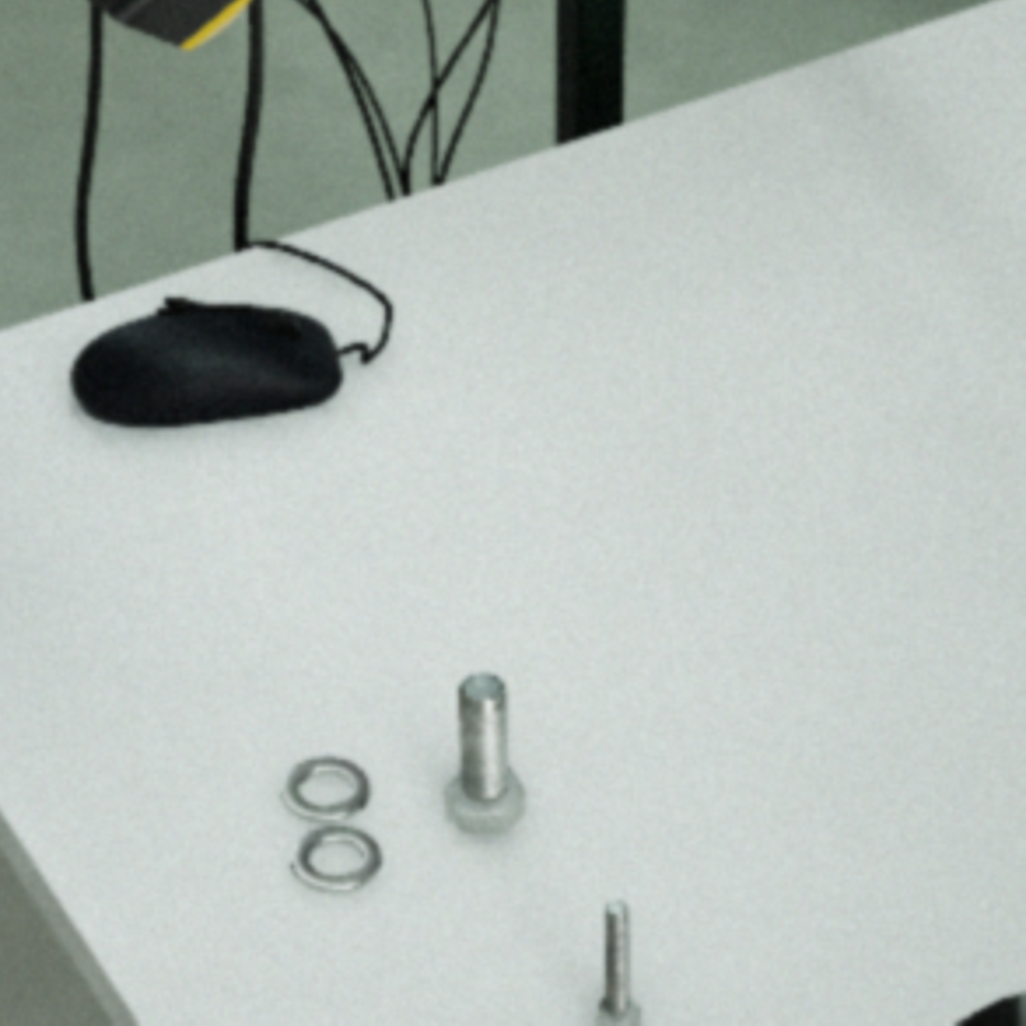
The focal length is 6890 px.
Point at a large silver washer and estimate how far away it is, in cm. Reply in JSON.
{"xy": [355, 796], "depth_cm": 281.6}
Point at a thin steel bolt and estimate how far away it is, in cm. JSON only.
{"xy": [621, 1010], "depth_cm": 270.4}
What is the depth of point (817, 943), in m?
2.741
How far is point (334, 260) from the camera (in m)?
3.091
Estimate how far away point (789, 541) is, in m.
2.929
